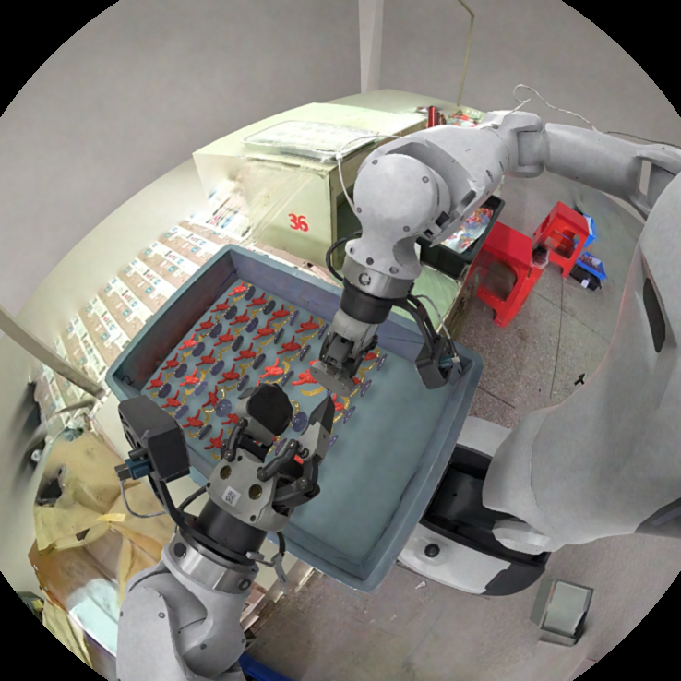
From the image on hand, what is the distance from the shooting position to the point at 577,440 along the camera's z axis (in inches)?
8.34

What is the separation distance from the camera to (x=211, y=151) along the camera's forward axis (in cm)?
58.6

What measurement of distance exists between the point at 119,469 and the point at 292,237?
677mm

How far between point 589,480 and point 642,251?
212 millimetres

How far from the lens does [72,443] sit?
40.2cm

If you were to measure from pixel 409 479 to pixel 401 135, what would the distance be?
867mm

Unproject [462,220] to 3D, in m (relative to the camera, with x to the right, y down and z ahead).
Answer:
(0.112, -0.111, 0.226)

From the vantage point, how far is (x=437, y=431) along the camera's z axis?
446 mm

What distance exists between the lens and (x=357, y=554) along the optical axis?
1.216ft

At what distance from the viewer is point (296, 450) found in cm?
20.2

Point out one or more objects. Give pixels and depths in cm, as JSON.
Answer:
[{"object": "red plastic stool", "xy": [510, 252], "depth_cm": 121.0}, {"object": "white tray", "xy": [283, 137], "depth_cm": 54.1}]

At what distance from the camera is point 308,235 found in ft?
2.158

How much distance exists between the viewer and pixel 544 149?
10.86 inches

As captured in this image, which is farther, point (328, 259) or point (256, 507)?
point (328, 259)

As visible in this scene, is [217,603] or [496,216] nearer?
[217,603]

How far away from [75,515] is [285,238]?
82.7 centimetres

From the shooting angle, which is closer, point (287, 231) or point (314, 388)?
point (314, 388)

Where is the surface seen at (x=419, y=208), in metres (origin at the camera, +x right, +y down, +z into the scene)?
(0.061, -0.102, 0.195)
